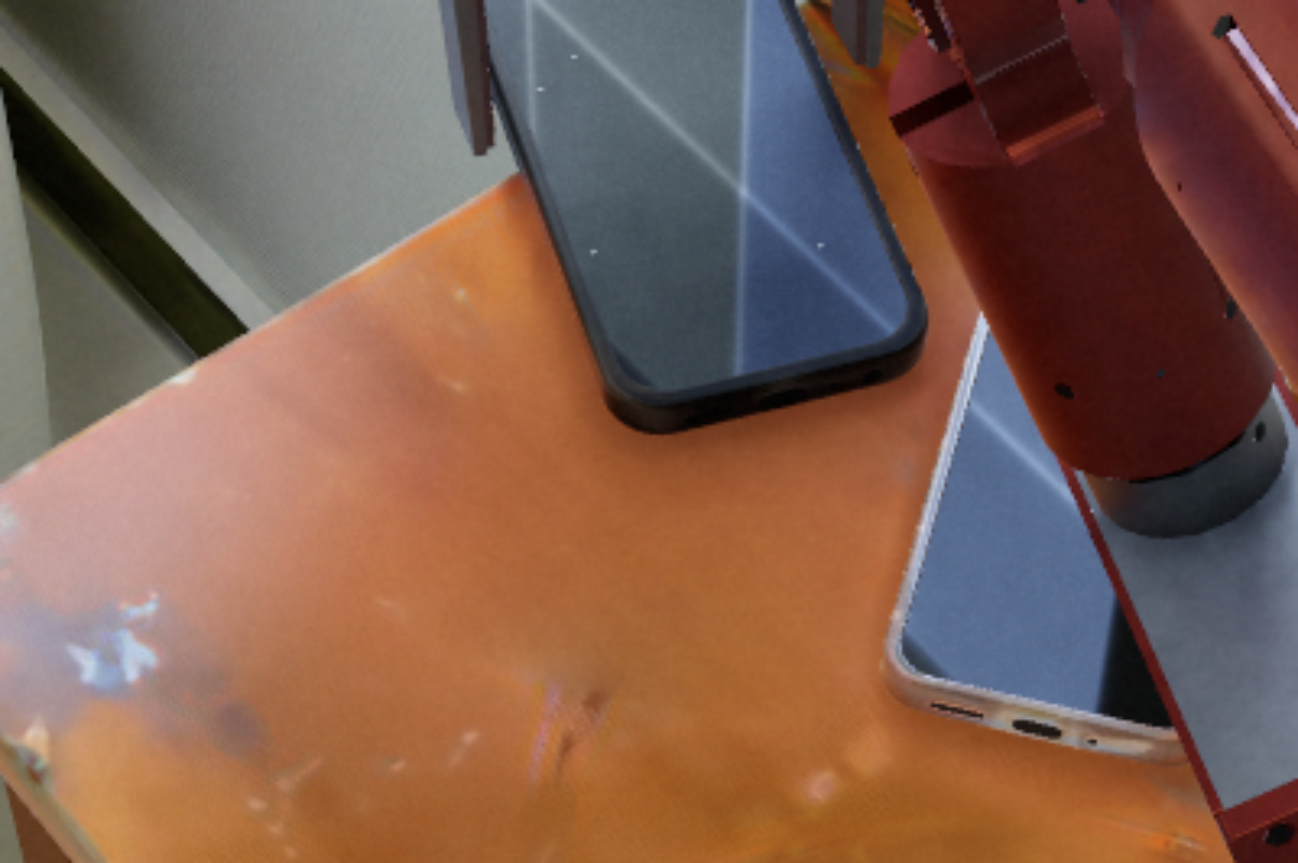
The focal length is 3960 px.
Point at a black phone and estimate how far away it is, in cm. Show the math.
Location: (686, 290)
Opposite edges: (532, 205), (836, 94)
Span in the image = sqrt((836 - 532)^2 + (205 - 94)^2) = 324 px
Real span: about 8.5 cm
Depth = focal length * real span / span in the image = 3960 * 8.5 / 324 = 103.9 cm
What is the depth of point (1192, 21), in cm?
50.7
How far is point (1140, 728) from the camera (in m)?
0.904
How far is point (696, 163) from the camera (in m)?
1.006
